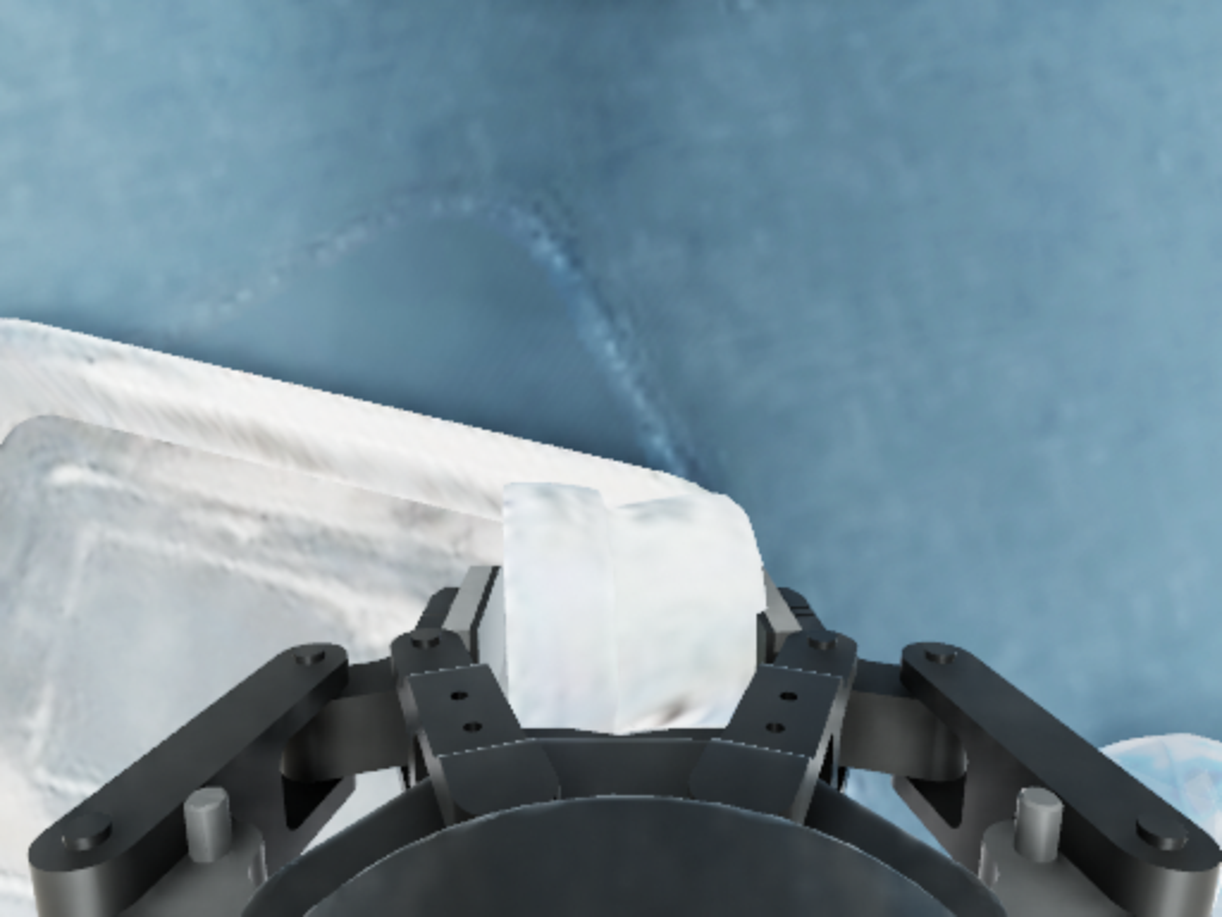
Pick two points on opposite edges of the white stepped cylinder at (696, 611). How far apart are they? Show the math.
Physical size ≈ 2.8 cm
Opposite edges: (615, 615), (766, 608)
Size in pixels = √((766 - 615)² + (615 - 608)²) = 151 px
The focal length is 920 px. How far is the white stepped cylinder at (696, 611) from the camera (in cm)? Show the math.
Depth = focal length × physical size / size in pixels = 920 × 2.8 / 151 = 17.1 cm
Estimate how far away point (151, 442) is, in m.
0.28
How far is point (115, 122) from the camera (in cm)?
27.7
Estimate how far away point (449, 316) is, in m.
0.28
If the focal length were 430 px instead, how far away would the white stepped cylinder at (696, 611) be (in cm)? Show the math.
Depth = focal length × physical size / size in pixels = 430 × 2.8 / 151 = 8.0 cm
